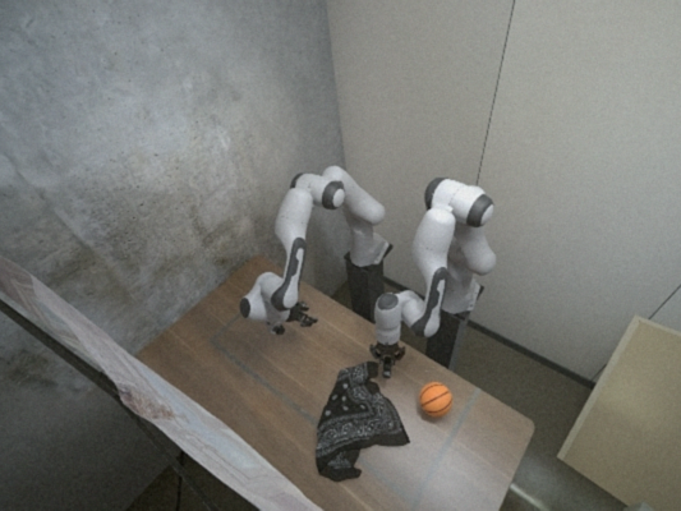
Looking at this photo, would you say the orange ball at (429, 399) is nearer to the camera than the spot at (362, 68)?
yes
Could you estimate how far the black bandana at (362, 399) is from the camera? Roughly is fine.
around 1.4 m
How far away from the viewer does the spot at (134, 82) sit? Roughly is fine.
around 1.2 m
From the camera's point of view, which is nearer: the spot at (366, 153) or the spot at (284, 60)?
the spot at (284, 60)
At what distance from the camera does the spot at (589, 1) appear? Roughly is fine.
around 1.1 m
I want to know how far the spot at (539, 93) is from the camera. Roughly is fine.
around 1.3 m
